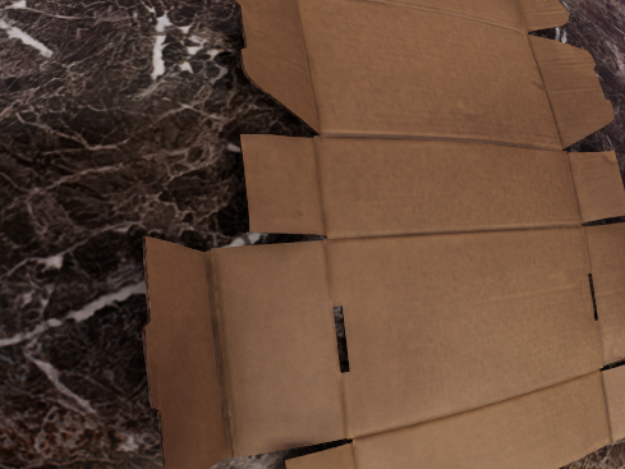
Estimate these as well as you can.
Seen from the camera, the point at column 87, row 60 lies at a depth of twenty centimetres.
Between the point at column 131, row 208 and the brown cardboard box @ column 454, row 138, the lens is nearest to the point at column 131, row 208.
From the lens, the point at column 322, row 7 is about twenty-five centimetres away.
